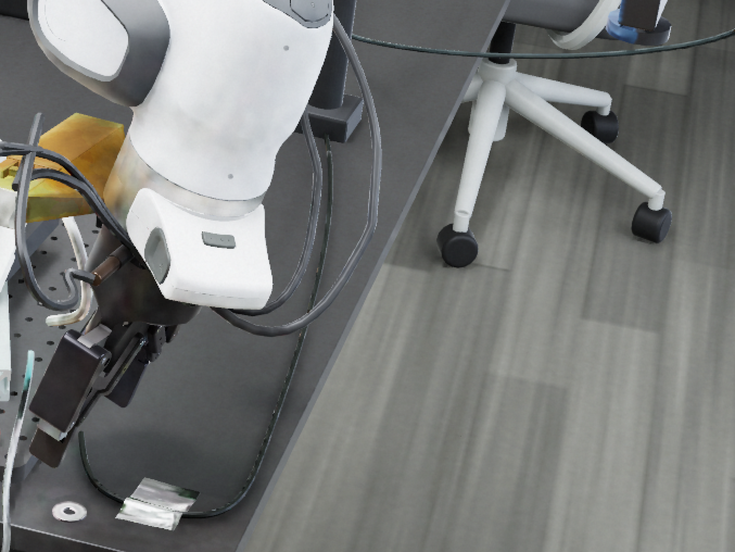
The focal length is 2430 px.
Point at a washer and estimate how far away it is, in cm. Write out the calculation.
Pixel: (78, 509)
Edge pixels: (52, 511), (86, 511)
Size in pixels = 86 - 52 = 34 px
Physical size ≈ 2.3 cm
Depth = focal length * physical size / size in pixels = 2430 * 2.3 / 34 = 164.4 cm
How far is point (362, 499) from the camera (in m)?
3.298
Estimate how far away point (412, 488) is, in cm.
333.7
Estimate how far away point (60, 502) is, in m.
1.600
